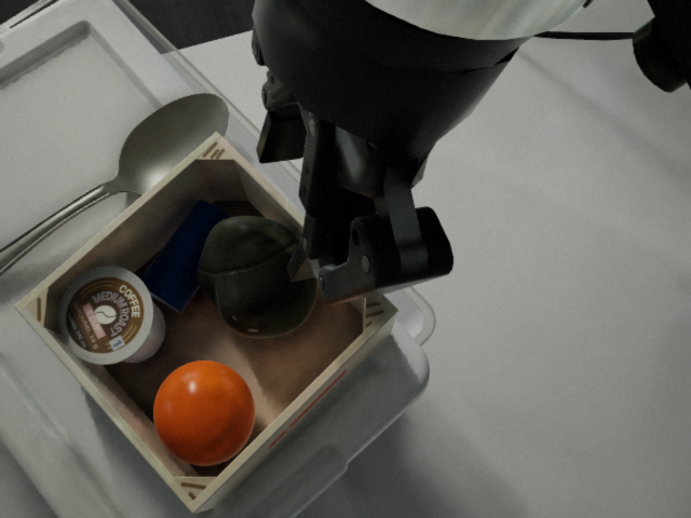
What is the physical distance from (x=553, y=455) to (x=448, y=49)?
1.372 ft

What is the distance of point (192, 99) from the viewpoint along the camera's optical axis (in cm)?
43.0

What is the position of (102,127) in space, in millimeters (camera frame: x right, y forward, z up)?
(-148, 444, 80)

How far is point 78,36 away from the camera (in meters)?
0.461

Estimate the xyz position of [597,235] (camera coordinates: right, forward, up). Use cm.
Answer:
(19.9, 57.5, 1.8)

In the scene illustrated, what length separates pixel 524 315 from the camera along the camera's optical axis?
0.551m

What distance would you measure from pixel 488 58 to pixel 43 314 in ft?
0.850

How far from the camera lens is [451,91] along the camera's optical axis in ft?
0.611

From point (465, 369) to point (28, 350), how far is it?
0.973ft

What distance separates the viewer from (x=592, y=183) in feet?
1.932

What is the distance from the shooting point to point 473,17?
0.149 m

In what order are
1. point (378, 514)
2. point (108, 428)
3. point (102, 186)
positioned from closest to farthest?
point (108, 428), point (102, 186), point (378, 514)

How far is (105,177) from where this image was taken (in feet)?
1.426

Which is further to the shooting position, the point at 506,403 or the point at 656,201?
the point at 656,201

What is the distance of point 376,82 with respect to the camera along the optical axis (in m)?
0.184

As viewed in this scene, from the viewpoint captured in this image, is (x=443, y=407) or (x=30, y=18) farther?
(x=443, y=407)

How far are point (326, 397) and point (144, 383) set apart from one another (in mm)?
100
